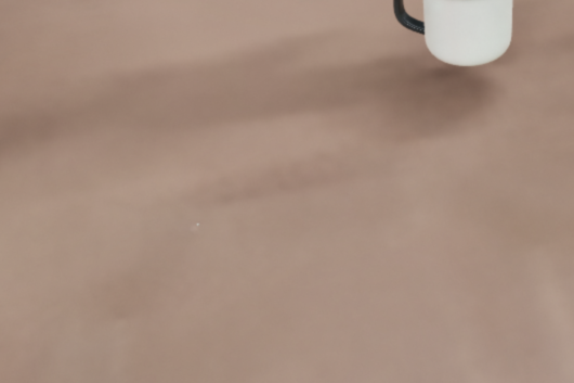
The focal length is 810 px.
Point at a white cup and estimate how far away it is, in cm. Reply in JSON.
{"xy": [473, 22], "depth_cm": 78.5}
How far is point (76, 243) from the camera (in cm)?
72.9
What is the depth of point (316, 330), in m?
0.635
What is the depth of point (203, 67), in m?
0.936
